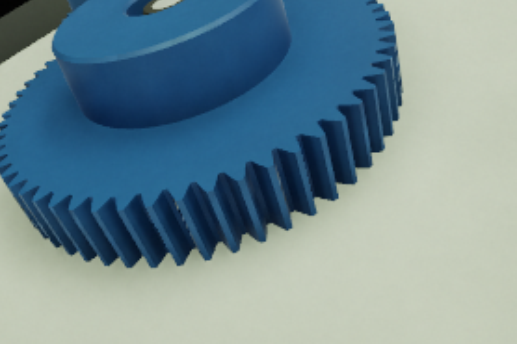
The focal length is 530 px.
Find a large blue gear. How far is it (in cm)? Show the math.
Pixel: (125, 105)
Edges: (6, 185), (393, 31)
Apparent size = √((393 − 6)² + (185 − 31)²) = 417 px
Real size ≈ 5.4 cm
Depth = focal length × real size ÷ apparent size = 530 × 5.4 ÷ 417 = 6.9 cm
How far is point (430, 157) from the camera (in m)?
0.061
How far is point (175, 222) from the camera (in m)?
0.056
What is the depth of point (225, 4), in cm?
6.4
